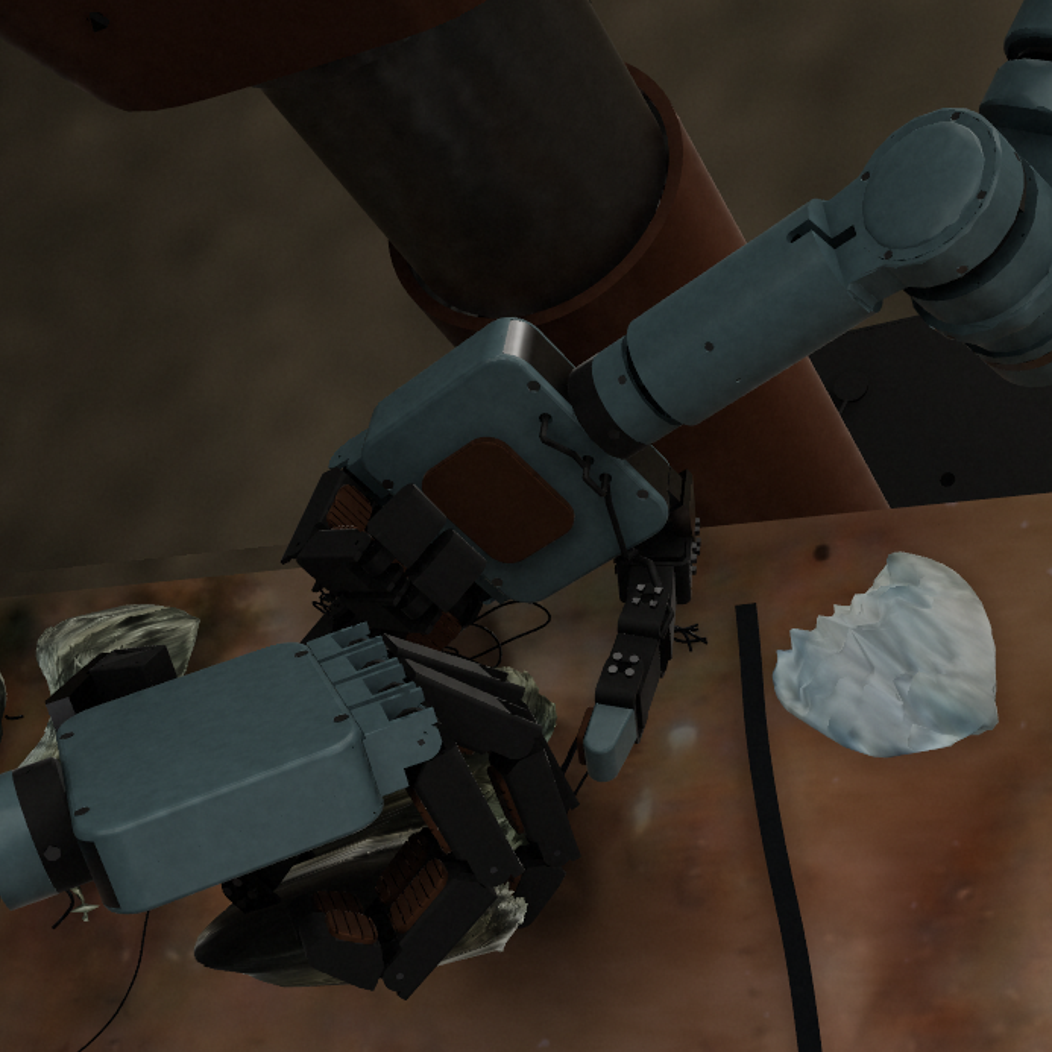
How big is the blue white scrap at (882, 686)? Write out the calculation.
Actual size ≈ 8.7 cm
Opposite edges: (822, 733), (983, 609)
Size in pixels = √((983 − 822)² + (733 − 609)²) = 203 px
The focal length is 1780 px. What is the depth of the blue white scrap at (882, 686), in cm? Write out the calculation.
Depth = focal length × actual size ÷ size in pixels = 1780 × 8.7 ÷ 203 = 76.3 cm
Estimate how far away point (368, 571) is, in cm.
69.4
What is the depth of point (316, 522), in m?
0.73
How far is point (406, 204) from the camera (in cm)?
77.0
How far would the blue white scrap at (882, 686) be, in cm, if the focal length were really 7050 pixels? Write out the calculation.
Depth = focal length × actual size ÷ size in pixels = 7050 × 8.7 ÷ 203 = 302.1 cm
